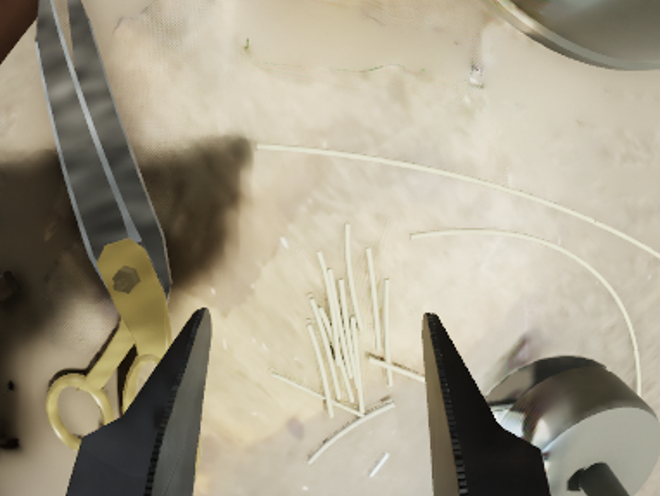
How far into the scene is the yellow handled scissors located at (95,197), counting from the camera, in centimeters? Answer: 19.1 centimeters
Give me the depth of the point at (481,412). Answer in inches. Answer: 2.9 inches
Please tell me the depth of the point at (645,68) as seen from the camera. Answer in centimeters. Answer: 17.9 centimeters
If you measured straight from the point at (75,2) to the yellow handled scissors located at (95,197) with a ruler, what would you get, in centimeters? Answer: 8.0 centimeters
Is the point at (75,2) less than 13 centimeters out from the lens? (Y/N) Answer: N
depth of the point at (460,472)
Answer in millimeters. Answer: 65 millimeters
